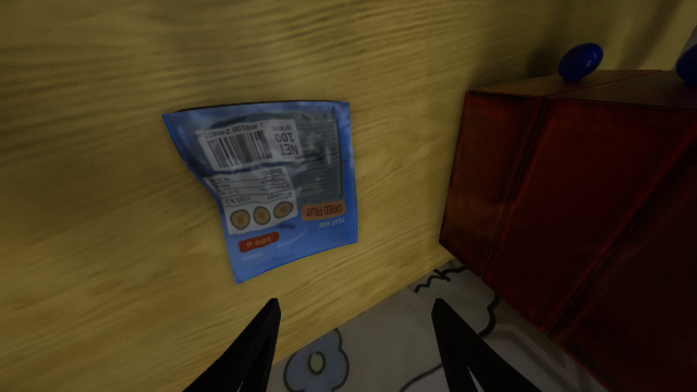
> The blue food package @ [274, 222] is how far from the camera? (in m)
0.191 metres
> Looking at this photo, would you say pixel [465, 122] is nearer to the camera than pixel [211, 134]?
no
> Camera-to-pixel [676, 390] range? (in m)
0.140 metres
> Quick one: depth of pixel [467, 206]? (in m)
0.257 metres
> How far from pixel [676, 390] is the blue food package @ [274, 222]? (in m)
0.303 metres
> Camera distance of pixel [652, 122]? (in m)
0.119 metres
